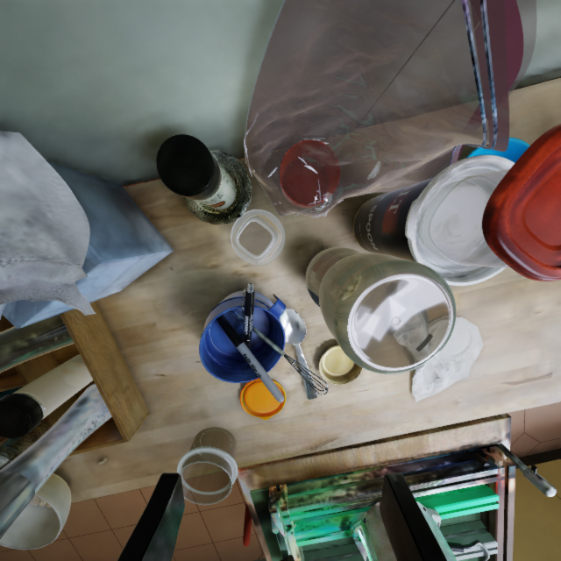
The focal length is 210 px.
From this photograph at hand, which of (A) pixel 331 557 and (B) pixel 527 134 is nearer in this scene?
(B) pixel 527 134

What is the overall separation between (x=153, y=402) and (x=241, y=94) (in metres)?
0.462

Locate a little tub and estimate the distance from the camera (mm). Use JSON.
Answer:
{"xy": [257, 234], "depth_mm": 249}

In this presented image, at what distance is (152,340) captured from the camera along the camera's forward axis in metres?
0.343

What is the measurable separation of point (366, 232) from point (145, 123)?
25.7 cm

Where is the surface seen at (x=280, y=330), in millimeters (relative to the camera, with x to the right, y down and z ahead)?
(-1, 69, 285)

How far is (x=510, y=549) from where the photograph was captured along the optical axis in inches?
18.90

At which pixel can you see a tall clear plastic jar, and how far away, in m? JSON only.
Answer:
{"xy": [409, 299], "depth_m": 0.137}

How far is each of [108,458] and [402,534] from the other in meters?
0.544

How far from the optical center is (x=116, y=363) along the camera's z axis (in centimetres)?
33.2

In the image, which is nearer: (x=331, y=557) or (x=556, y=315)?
(x=556, y=315)

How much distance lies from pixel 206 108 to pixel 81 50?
0.293ft

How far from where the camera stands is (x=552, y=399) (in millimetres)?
388

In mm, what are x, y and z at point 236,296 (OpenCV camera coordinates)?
(-60, 22, 283)

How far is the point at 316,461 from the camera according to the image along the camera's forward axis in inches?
18.39

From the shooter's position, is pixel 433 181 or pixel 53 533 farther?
pixel 53 533

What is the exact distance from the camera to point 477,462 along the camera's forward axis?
44.3cm

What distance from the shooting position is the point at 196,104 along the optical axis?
0.181 metres

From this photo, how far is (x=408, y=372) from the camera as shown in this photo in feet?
1.209
